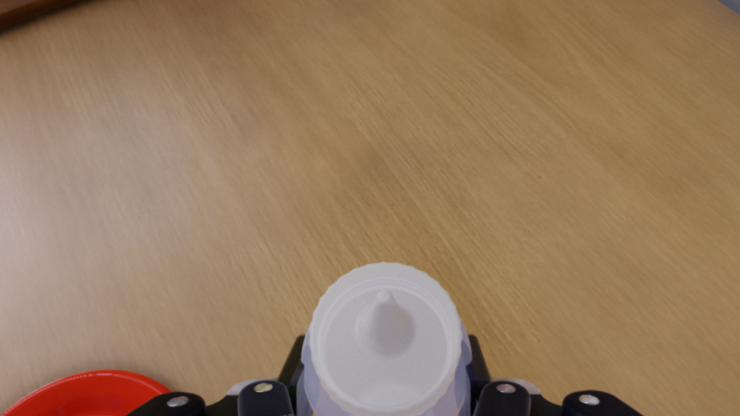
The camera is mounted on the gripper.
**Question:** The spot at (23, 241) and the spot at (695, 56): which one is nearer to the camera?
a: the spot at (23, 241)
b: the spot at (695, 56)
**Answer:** a: the spot at (23, 241)

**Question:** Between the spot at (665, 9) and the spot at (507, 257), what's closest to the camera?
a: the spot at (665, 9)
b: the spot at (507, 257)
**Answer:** b: the spot at (507, 257)

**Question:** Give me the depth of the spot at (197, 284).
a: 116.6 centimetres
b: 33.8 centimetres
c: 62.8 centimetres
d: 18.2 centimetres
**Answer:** b: 33.8 centimetres

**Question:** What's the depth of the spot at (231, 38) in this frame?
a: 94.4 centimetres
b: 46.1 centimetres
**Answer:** b: 46.1 centimetres

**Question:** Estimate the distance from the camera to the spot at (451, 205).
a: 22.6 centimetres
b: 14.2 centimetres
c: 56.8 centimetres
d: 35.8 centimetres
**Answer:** d: 35.8 centimetres

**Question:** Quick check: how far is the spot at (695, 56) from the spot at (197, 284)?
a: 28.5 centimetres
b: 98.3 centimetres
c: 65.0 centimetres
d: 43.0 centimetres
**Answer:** d: 43.0 centimetres

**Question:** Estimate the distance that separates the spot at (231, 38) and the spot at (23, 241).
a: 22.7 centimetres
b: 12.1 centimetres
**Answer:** a: 22.7 centimetres

